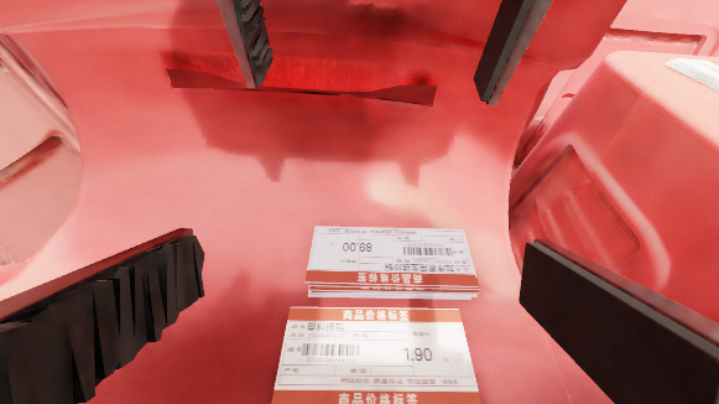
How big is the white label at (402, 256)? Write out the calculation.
Real span ≈ 9.3 cm
Endpoints: (309, 254), (470, 258)
Span in pixels = √((470 − 309)² + (258 − 254)²) = 161 px
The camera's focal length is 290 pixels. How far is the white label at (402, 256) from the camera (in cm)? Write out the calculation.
Depth = focal length × real span ÷ span in pixels = 290 × 9.3 ÷ 161 = 16.8 cm
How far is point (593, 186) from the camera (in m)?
0.262
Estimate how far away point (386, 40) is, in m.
0.179
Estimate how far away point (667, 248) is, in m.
0.188
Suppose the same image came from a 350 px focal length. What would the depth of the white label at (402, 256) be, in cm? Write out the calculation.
Depth = focal length × real span ÷ span in pixels = 350 × 9.3 ÷ 161 = 20.2 cm
